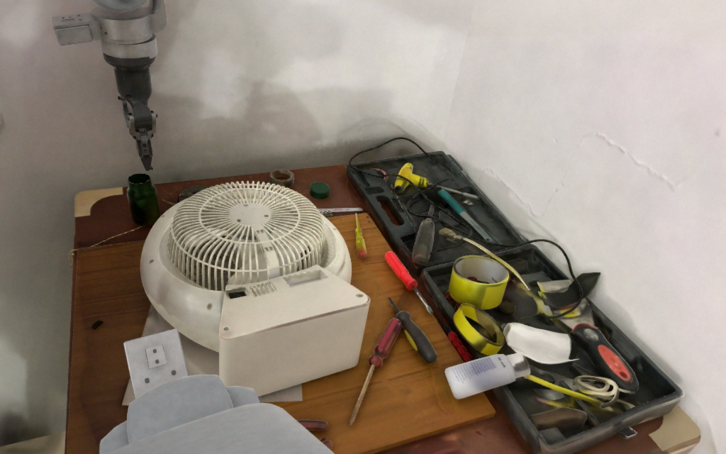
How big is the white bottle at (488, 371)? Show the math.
Actual span ≈ 8.4 cm
Edges: (449, 384), (511, 365)
Span in the image = √((511 − 449)² + (384 − 365)²) = 65 px
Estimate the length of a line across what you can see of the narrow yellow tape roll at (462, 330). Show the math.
Actual span ≈ 7.8 cm
Edges: (456, 312), (501, 346)
Span in the image = √((501 − 456)² + (346 − 312)²) = 56 px
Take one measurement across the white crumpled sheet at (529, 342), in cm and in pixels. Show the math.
Actual span ≈ 9.7 cm
Edges: (505, 337), (570, 352)
Span in the image = √((570 − 505)² + (352 − 337)²) = 67 px
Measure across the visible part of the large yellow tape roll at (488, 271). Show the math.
Actual span ≈ 8.3 cm
Edges: (451, 275), (505, 288)
Span in the image = √((505 − 451)² + (288 − 275)²) = 56 px
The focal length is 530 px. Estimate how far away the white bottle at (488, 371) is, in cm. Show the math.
Distance = focal length × actual span ÷ span in the image = 530 × 8.4 ÷ 65 = 68.5 cm
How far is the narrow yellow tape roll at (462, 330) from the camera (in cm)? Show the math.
Distance = focal length × actual span ÷ span in the image = 530 × 7.8 ÷ 56 = 73.8 cm
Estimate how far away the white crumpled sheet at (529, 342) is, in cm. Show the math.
Distance = focal length × actual span ÷ span in the image = 530 × 9.7 ÷ 67 = 76.7 cm
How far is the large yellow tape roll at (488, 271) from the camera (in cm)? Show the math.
Distance = focal length × actual span ÷ span in the image = 530 × 8.3 ÷ 56 = 78.6 cm
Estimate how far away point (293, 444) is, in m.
0.179
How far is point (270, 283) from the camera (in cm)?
66.8
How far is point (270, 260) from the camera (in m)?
0.671
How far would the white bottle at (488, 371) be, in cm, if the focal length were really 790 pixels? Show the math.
Distance = focal length × actual span ÷ span in the image = 790 × 8.4 ÷ 65 = 102.1 cm
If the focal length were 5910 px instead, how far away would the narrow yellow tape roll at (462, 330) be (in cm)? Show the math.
Distance = focal length × actual span ÷ span in the image = 5910 × 7.8 ÷ 56 = 823.2 cm
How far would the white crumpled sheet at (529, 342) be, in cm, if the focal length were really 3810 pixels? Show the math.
Distance = focal length × actual span ÷ span in the image = 3810 × 9.7 ÷ 67 = 551.6 cm
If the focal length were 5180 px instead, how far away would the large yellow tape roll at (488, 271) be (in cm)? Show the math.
Distance = focal length × actual span ÷ span in the image = 5180 × 8.3 ÷ 56 = 767.8 cm
